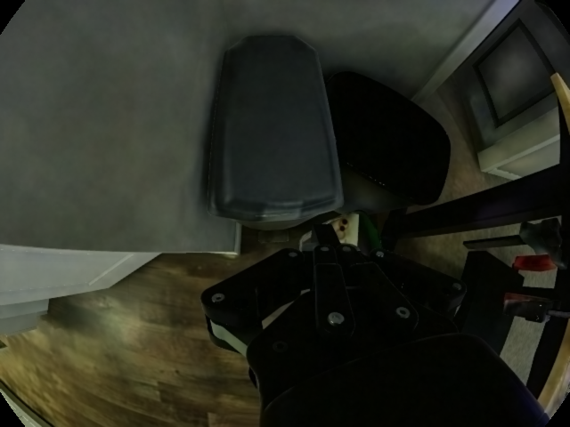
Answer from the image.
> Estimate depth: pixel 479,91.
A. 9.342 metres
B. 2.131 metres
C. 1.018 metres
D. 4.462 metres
C
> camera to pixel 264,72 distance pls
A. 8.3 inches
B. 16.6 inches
B
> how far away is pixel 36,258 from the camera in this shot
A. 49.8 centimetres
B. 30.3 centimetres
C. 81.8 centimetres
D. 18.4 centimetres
B
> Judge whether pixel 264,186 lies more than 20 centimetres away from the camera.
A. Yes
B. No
A
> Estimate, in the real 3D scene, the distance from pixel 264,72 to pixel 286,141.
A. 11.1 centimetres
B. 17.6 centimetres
B
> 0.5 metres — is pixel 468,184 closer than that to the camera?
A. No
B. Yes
A
